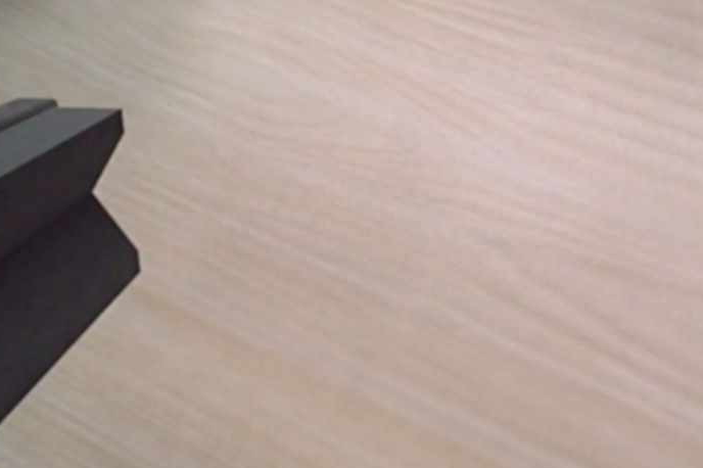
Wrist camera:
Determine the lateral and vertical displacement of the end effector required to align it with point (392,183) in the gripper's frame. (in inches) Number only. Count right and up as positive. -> -1.0, -2.1
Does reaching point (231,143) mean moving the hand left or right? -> left
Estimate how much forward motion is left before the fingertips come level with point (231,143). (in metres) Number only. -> 0.209
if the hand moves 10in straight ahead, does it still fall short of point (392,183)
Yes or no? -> No.
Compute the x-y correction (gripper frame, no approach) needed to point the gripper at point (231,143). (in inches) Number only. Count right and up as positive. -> -3.3, -1.8
